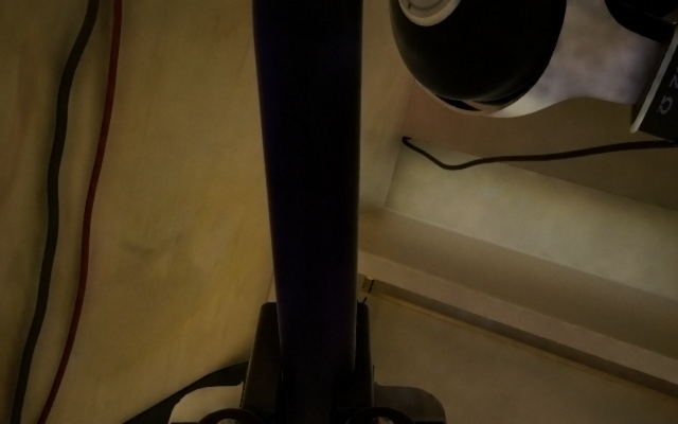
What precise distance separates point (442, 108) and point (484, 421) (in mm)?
361

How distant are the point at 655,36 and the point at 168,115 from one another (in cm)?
24.8

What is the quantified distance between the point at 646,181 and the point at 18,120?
1.972 ft

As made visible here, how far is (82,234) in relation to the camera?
1.045 ft

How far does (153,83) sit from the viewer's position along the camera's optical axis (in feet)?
1.099

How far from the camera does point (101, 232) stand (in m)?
0.333

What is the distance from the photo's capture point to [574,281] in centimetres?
64.2

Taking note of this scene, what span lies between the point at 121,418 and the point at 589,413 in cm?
52.0

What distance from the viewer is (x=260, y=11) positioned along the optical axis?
0.243ft

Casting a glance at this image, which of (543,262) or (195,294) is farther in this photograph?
(543,262)

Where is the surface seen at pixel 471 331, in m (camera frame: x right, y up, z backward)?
(0.152, -0.136, -0.749)

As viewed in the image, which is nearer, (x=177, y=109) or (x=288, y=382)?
(x=288, y=382)

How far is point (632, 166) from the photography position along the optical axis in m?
0.672

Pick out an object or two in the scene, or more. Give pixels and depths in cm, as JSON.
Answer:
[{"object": "black cable", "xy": [61, 101], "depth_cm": 27.6}]

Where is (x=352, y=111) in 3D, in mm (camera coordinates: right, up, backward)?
(2, 12, -82)

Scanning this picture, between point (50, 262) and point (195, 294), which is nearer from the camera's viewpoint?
point (50, 262)

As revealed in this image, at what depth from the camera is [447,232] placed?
72.6 centimetres

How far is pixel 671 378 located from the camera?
468mm
